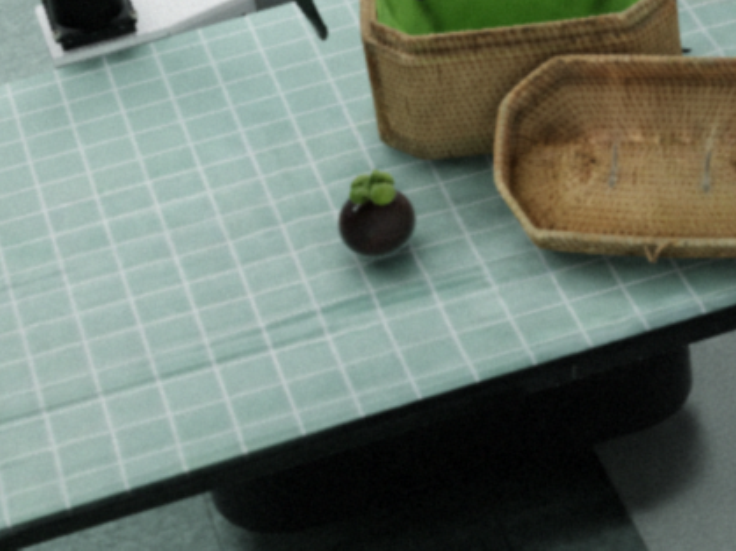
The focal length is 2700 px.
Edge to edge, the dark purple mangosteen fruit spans 0.06 m.
